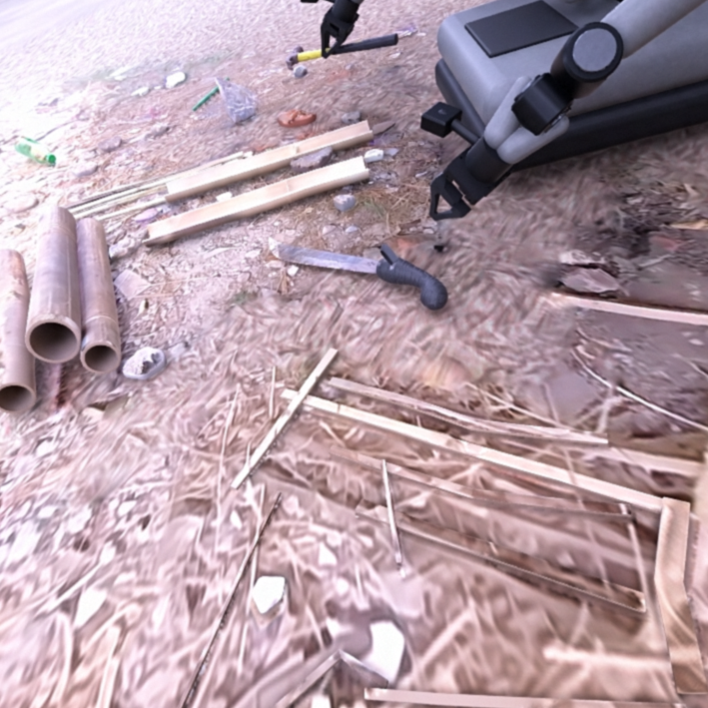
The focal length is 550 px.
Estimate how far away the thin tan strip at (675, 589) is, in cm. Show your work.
True size ≈ 18.0 cm
Edges: (666, 497), (687, 693)
Size in the image = sqrt((687 - 666)^2 + (693 - 497)^2) = 197 px
Depth = focal length * true size / size in the image = 550 * 18.0 / 197 = 50.3 cm
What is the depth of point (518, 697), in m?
0.48
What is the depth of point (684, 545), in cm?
52.3
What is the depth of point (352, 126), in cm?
132.1
